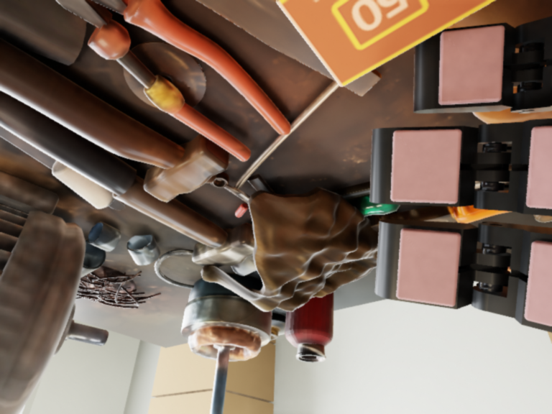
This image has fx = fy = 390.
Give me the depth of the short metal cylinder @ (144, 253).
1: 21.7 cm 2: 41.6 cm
2
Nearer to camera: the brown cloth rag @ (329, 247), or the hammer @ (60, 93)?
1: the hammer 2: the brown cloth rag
1
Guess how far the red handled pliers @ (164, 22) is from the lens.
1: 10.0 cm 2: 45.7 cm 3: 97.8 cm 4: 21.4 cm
4
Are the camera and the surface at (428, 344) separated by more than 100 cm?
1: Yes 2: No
1
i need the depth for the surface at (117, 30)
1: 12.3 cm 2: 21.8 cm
2
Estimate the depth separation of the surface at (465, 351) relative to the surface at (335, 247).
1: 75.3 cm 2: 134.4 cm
2
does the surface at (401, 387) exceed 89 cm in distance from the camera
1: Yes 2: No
1
